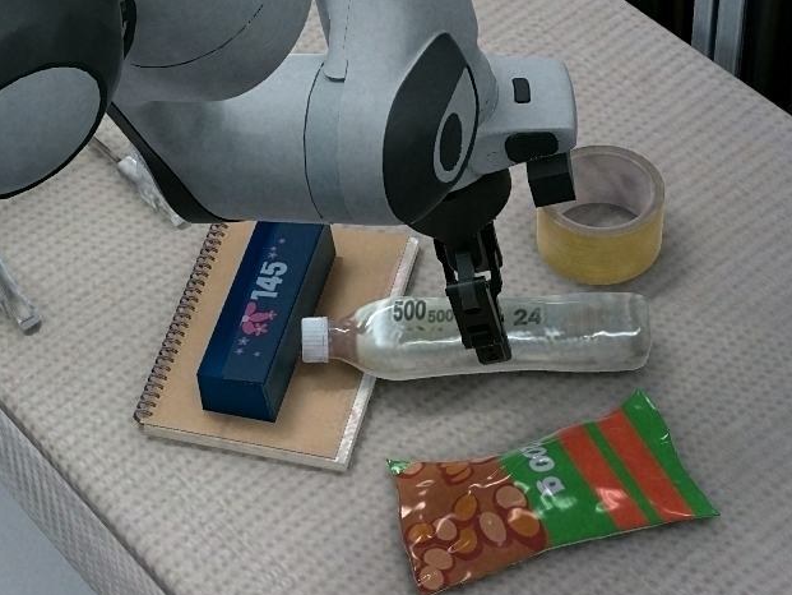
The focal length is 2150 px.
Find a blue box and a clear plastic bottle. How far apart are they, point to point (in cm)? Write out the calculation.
Blue box: pixel (239, 377), depth ≈ 144.3 cm
Clear plastic bottle: pixel (611, 341), depth ≈ 144.6 cm
Offset in the image plane ≈ 25.1 cm
Depth offset = 144.6 − 144.3 = 0.3 cm
Distance = √(offset in the image plane² + depth offset²) = √(25.1² + 0.3²) = 25.1 cm
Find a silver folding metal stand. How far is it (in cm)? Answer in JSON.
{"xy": [1, 290], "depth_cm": 155.3}
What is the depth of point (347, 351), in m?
1.464
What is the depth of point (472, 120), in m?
1.220
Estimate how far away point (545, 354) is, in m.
1.453
